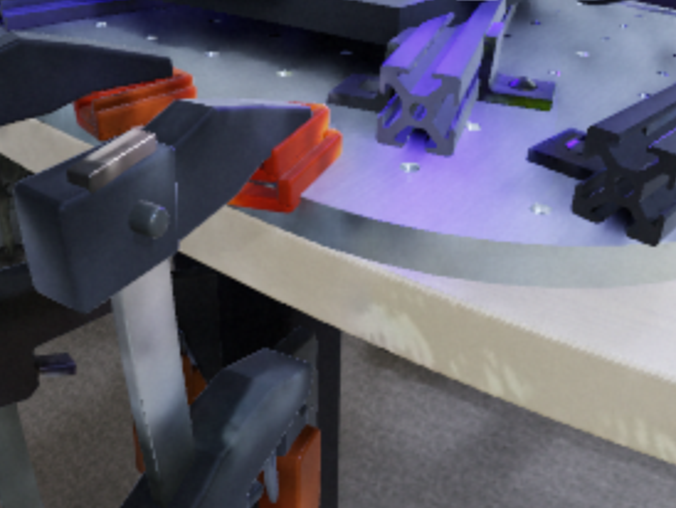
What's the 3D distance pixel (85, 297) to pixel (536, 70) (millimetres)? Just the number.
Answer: 223
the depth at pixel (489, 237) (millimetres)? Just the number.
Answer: 169
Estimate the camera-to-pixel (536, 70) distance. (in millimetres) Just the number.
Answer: 285
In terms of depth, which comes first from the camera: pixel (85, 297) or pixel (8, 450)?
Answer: pixel (85, 297)
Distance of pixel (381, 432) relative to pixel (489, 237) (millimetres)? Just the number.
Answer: 1005
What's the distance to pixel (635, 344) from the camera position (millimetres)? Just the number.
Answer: 154
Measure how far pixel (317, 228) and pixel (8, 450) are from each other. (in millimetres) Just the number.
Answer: 161
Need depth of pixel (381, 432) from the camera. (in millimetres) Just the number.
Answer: 1130
